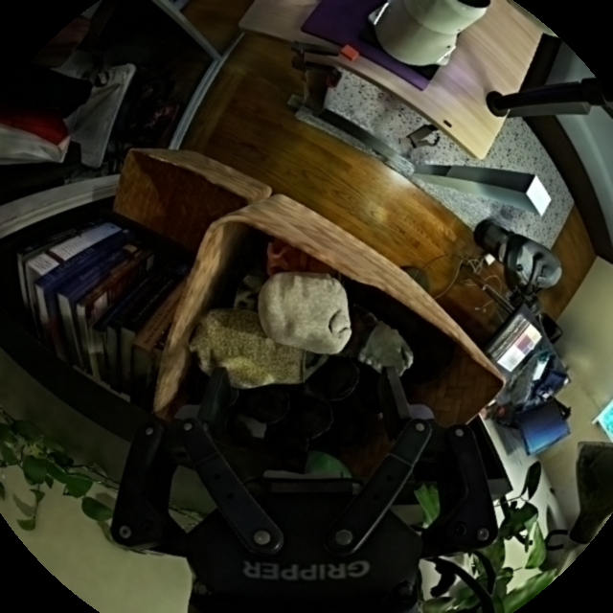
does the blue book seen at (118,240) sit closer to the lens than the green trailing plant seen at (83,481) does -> no
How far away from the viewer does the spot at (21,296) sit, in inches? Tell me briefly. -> The spot at (21,296) lies at roughly 9.7 inches from the camera.
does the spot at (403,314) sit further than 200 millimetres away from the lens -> yes
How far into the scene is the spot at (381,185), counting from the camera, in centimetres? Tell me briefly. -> From where the picture was taken, the spot at (381,185) is about 136.3 centimetres away.
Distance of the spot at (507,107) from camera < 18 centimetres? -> no
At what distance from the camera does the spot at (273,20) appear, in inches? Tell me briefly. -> The camera is separated from the spot at (273,20) by 11.2 inches.
